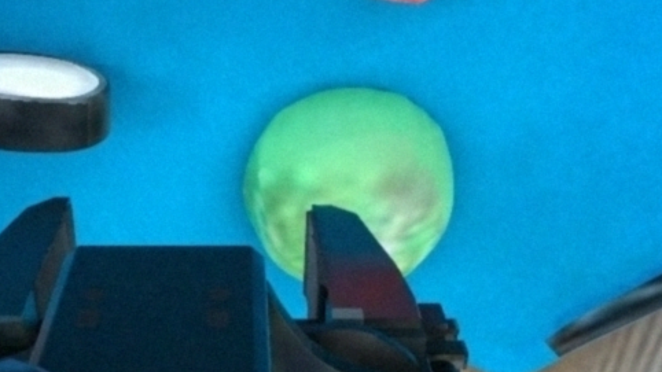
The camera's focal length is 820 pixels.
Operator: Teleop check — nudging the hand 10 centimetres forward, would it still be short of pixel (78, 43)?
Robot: Nope.
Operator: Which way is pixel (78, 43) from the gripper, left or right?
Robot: Left.
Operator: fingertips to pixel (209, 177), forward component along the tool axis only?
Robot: 59 millimetres.
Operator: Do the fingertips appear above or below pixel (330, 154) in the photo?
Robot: In the photo, the fingertips are below pixel (330, 154).
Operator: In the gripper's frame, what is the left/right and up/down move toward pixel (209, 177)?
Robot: Right by 1 millimetre, then down by 14 millimetres.
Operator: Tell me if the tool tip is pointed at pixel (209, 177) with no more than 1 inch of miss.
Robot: Yep.
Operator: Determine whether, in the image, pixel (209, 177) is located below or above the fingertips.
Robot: In the image, pixel (209, 177) is above the fingertips.
